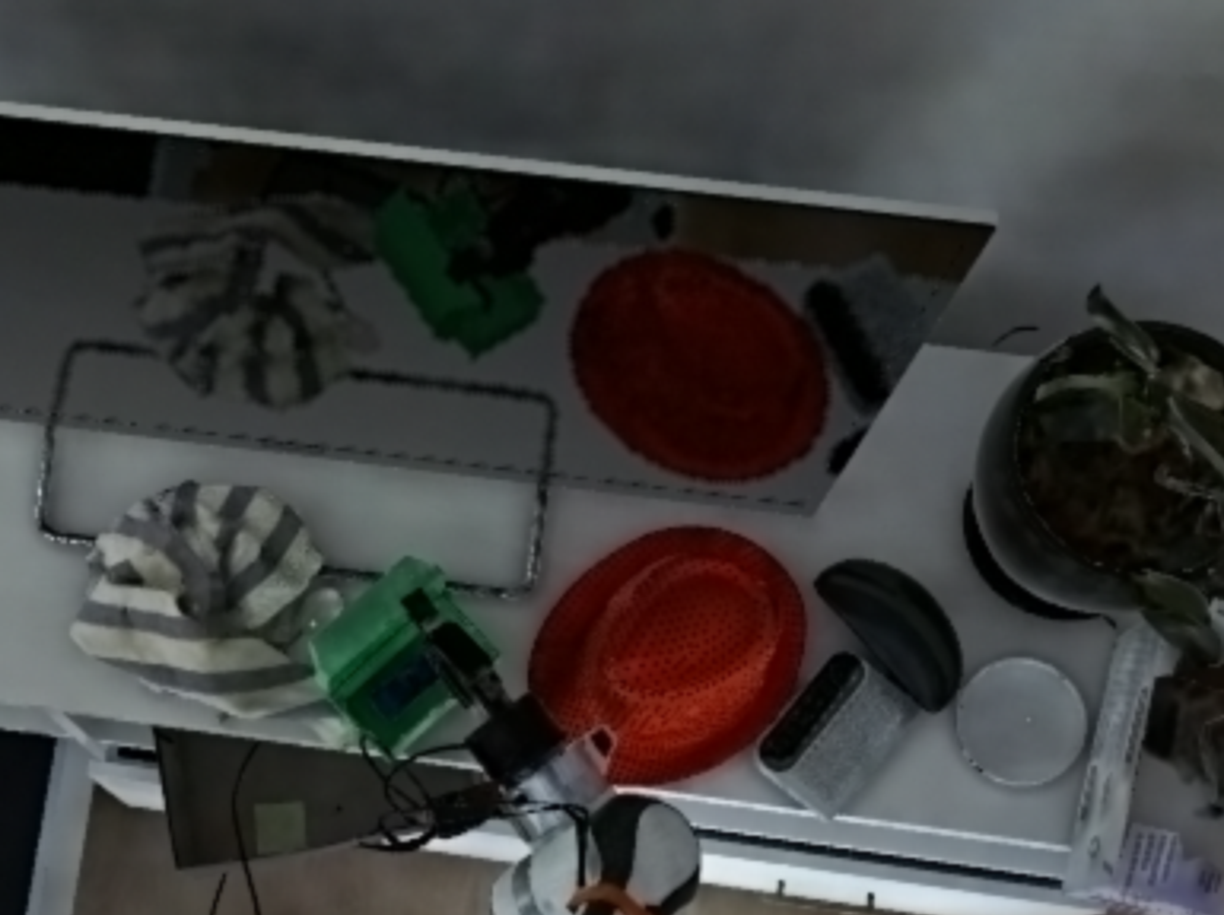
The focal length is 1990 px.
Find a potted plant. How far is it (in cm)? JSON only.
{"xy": [1139, 452], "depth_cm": 157.8}
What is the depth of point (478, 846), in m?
2.157
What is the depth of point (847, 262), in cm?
128.8
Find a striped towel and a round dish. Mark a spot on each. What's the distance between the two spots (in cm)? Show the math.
Striped towel: at (249, 554), depth ≈ 178.2 cm
Round dish: at (1009, 719), depth ≈ 177.3 cm
Gap in the image plane ≈ 69.5 cm
Depth gap = 178.2 - 177.3 = 0.9 cm
Total distance = √(gap in the image plane² + depth gap²) = √(69.5² + 0.9²) = 69.5 cm
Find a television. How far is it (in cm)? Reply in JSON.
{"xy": [338, 344], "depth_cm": 154.4}
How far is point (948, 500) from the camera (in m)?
1.815
